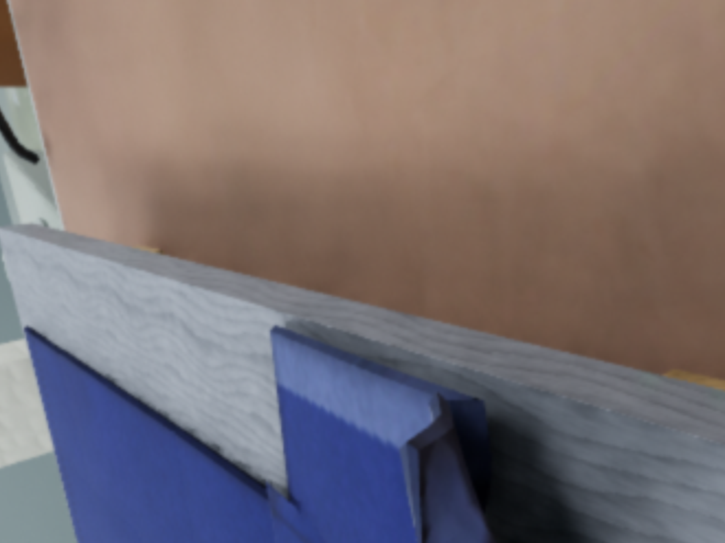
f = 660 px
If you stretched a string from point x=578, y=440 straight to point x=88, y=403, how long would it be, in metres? 0.293
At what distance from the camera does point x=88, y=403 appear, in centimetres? 33.9
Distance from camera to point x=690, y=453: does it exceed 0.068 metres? Yes
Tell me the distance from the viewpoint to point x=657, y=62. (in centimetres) 16.5
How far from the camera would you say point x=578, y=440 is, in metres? 0.106
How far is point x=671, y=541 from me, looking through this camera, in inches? 3.7
